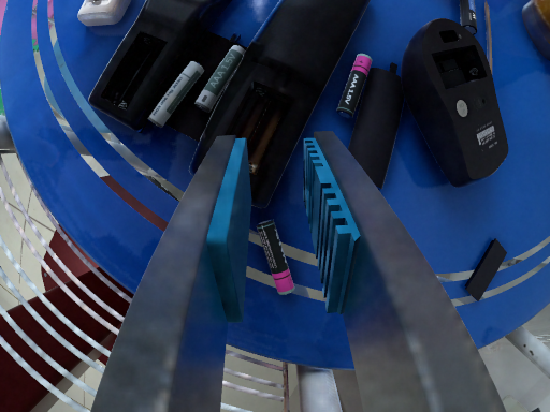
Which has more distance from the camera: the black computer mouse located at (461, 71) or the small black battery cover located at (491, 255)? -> small black battery cover
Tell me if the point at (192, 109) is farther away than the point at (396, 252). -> yes
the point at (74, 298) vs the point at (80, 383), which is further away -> point at (74, 298)
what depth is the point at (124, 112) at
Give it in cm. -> 14.2
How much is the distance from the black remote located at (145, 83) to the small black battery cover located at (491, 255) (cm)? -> 26.6
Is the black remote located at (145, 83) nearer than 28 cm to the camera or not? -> yes
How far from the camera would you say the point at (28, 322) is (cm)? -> 27.8
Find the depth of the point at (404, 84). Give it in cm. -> 13.8
